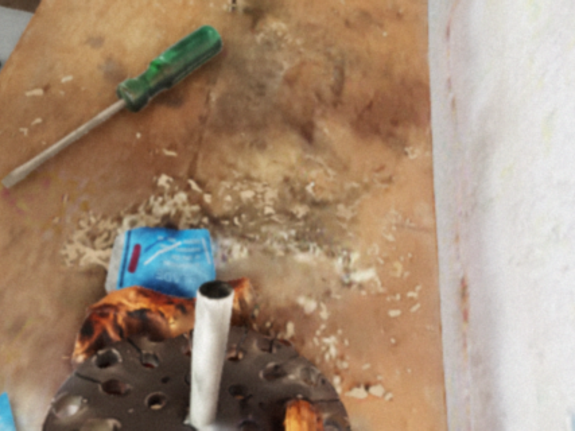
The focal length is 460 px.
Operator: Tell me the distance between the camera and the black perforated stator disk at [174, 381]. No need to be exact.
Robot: 23 cm
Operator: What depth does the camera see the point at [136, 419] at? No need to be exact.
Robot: 21 cm
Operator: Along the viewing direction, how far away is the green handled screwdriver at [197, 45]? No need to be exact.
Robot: 36 cm
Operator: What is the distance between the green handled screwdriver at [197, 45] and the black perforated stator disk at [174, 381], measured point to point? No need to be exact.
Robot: 25 cm
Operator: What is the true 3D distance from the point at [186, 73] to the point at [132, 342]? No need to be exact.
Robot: 21 cm
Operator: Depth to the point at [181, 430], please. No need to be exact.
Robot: 20 cm
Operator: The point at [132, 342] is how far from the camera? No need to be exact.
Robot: 25 cm
